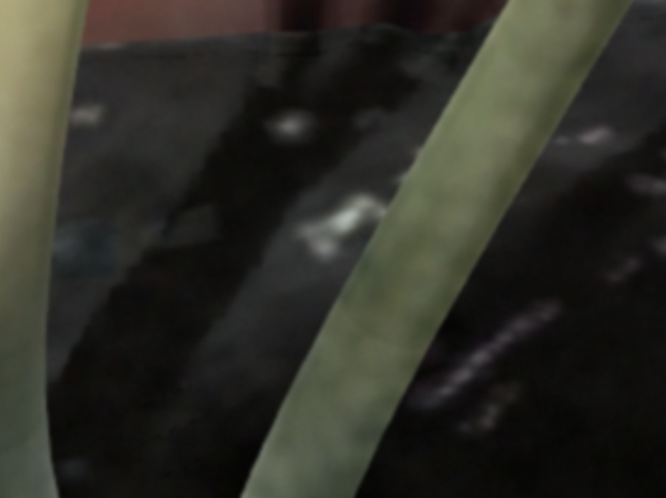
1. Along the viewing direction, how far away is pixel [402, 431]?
13.2 cm.
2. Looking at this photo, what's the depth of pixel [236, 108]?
16.2 cm.
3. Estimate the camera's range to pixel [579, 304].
14.3 cm.
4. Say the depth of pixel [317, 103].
16.7 cm.
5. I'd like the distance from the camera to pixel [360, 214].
15.2 cm.
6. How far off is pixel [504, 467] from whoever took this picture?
12.9 cm.
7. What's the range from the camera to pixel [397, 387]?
10.7 cm.
